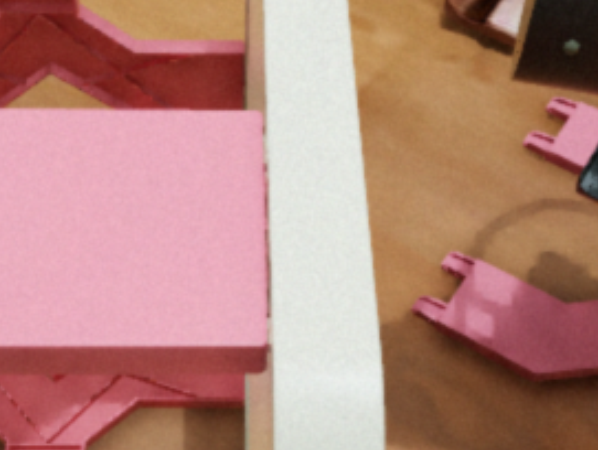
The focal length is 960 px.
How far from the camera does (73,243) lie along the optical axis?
0.130 meters

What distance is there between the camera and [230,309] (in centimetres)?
12.5

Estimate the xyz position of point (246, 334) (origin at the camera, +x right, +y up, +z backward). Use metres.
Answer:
(-0.007, -0.014, -0.123)

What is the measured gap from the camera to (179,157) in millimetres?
140

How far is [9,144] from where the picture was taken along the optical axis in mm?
139

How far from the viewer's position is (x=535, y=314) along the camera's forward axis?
436mm

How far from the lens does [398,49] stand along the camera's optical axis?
0.546m

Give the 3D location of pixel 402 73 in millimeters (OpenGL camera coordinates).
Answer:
(56, 82, -535)

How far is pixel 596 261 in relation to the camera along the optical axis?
18.35 inches

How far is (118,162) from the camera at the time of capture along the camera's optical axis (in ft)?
0.455

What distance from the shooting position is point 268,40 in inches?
6.06
